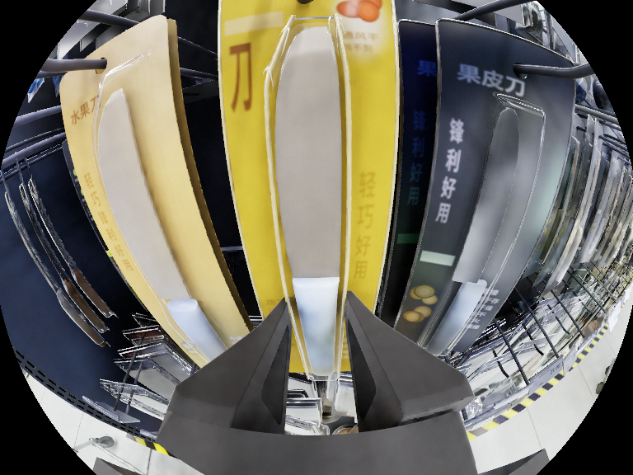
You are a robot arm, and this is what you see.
how about point [275, 261], is it farther than 6 centimeters from the camera
Return a boolean.
true
If I'm looking through this camera, how far away is the paring knife packet @ [509, 171]?
7.9 centimeters
distance from camera to the hanging yellow knife packet @ [208, 320]?
11.8 centimeters
Okay, how far behind point [368, 273] does point [241, 247] sit?
38.7 centimeters
What depth does the camera see point [469, 88] at?
7.3 centimeters
